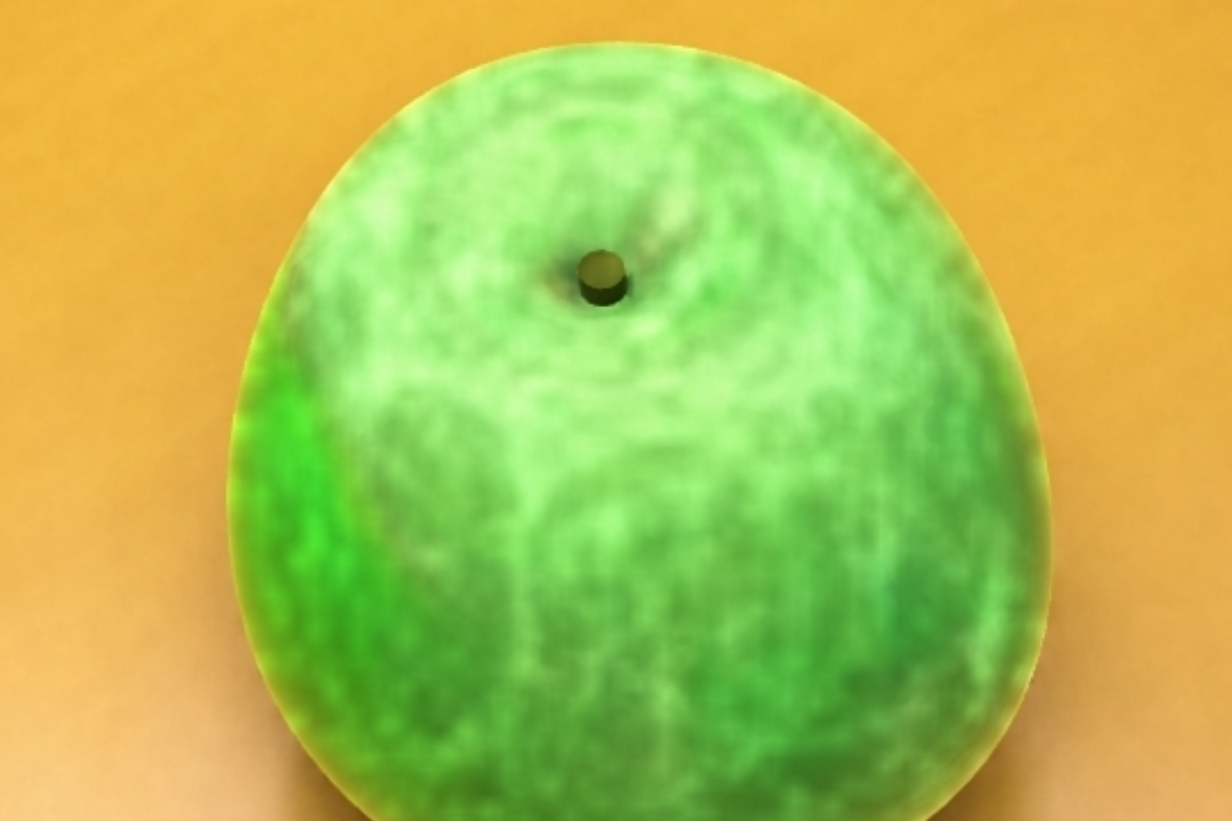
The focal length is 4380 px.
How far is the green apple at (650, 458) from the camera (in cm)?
38.2
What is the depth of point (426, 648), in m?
0.36
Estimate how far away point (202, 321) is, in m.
0.45
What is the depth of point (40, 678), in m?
0.43
